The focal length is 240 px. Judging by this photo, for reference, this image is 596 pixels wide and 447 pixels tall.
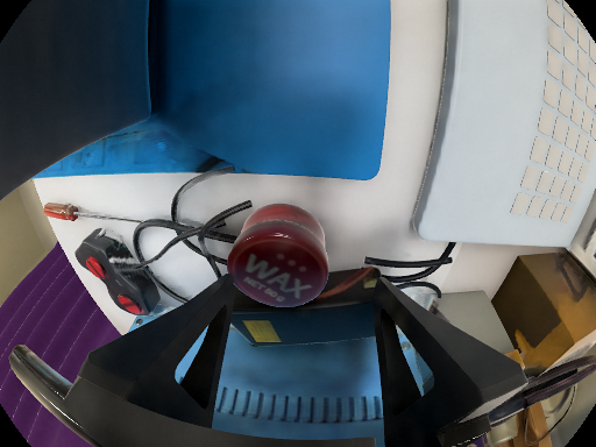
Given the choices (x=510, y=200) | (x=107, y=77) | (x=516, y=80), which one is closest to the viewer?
(x=107, y=77)

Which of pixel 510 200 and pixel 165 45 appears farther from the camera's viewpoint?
pixel 510 200

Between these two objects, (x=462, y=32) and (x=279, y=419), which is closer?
(x=462, y=32)

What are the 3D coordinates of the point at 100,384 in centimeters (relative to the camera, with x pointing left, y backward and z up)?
(4.4, -3.2, -3.6)

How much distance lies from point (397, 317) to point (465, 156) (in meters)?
0.088

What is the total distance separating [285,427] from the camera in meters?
0.118

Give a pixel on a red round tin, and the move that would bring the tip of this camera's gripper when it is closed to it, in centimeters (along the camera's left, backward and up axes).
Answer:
(296, 218), offset (0.4, -1.5, 3.3)

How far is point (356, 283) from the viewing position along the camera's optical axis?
14.8 cm

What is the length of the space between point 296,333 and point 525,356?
0.657 ft

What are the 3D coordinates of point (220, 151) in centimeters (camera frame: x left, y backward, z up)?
(4.2, -12.1, 3.9)

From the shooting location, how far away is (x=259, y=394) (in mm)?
140

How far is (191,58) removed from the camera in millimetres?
93

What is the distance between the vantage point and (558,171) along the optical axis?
9.2 cm

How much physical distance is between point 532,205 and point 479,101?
0.291 feet

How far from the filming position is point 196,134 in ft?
0.379

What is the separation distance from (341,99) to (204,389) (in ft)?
0.468

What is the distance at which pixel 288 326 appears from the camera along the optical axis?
0.153m

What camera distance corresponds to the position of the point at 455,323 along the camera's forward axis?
145 mm

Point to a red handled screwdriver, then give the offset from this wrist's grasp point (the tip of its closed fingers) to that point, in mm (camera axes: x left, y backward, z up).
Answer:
(65, 208), offset (207, -30, 43)
